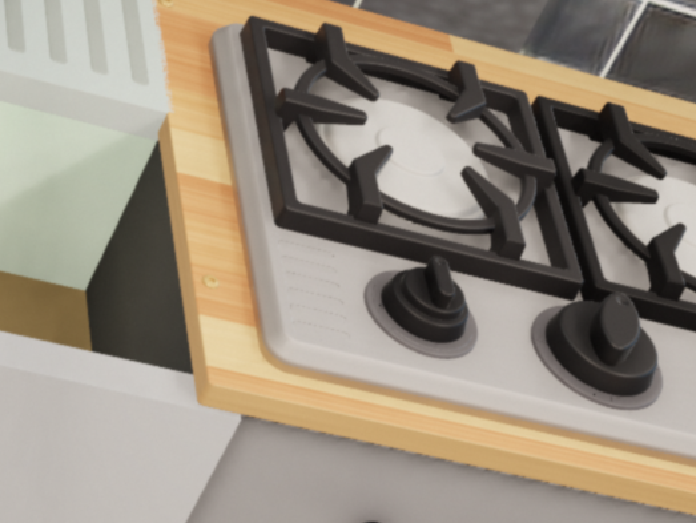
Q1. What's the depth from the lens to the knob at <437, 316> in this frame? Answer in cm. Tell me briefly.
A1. Its depth is about 114.1 centimetres.

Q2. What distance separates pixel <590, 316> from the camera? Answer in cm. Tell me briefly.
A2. Somewhere near 118.5 centimetres.

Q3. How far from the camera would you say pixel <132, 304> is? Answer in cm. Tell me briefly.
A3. Roughly 120.5 centimetres.

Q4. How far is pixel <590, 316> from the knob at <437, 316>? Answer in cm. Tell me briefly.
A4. ~7.8 centimetres

